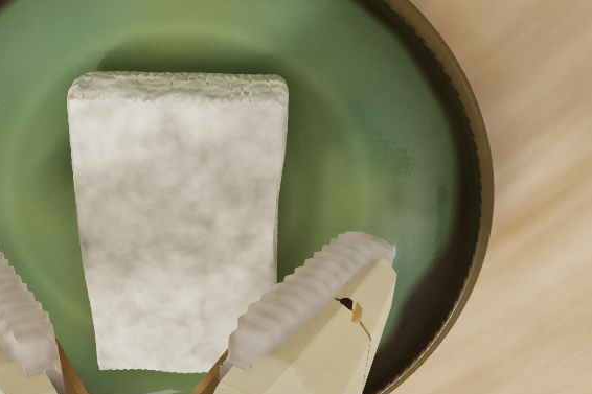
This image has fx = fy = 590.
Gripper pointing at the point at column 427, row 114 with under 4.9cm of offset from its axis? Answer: no
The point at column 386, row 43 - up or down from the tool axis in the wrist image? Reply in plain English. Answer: It's up.
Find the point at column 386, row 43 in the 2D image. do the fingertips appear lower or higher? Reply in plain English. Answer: The fingertips are lower in the 2D image.
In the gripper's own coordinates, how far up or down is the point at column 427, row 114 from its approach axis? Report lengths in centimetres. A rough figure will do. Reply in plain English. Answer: It's 4cm up.
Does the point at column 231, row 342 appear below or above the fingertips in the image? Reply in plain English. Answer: In the image, the point at column 231, row 342 is below the fingertips.
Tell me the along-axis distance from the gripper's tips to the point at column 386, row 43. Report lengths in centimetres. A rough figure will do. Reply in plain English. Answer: It's 2cm.
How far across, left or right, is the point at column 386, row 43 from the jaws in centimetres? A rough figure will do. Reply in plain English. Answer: I'd say 7cm right.
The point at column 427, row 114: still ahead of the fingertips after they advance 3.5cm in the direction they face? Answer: no
